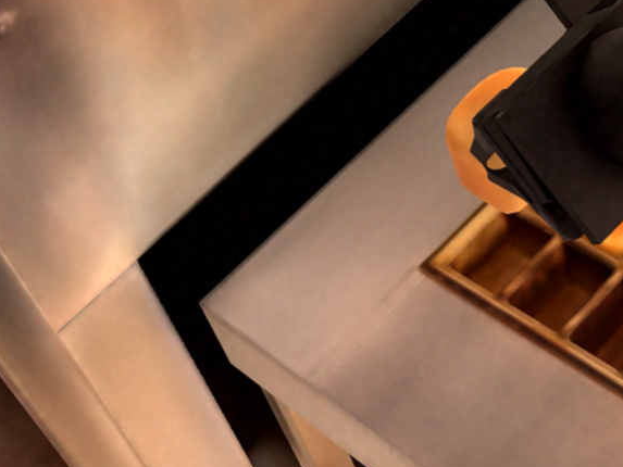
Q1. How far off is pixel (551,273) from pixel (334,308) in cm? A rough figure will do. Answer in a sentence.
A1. The distance is about 14 centimetres.

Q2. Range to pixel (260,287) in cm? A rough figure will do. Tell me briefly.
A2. Somewhere near 93 centimetres.

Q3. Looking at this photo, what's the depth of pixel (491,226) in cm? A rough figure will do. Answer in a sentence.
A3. Its depth is about 92 centimetres.

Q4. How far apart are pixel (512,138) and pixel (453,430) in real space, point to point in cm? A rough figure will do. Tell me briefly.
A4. Close to 32 centimetres.

